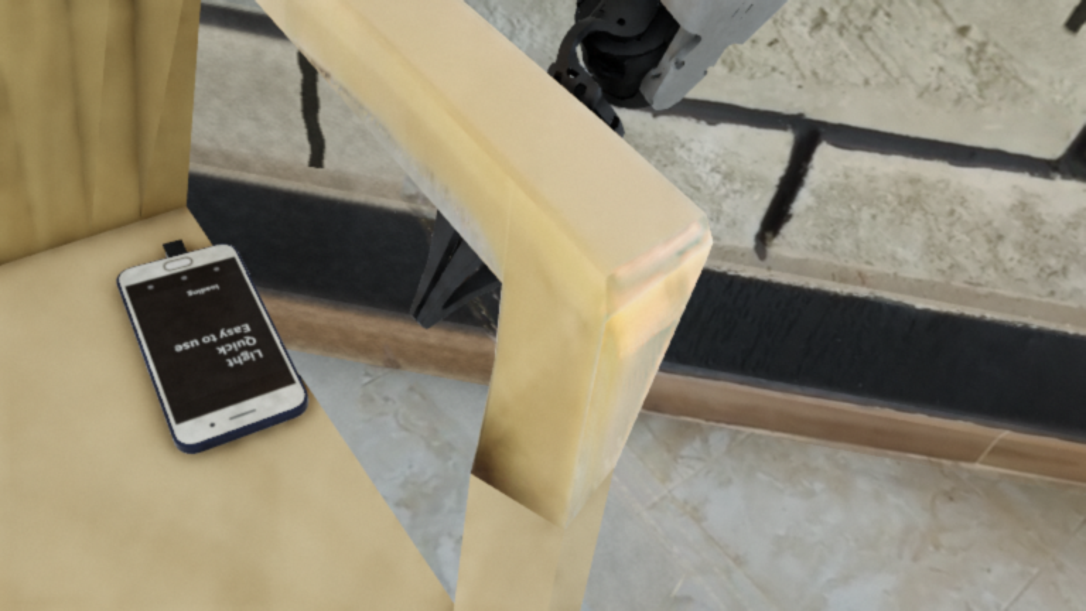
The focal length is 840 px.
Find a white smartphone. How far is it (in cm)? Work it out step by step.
Position in the image: (211, 301)
Edge pixels: (144, 361), (269, 316)
Size in the image = √((269 - 144)² + (361 - 316)²) = 133 px
Physical size ≈ 7.4 cm
Depth = focal length · physical size / size in the image = 840 · 7.4 / 133 = 46.7 cm
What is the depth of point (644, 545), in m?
0.92
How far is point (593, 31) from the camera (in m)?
0.49
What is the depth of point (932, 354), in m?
0.94
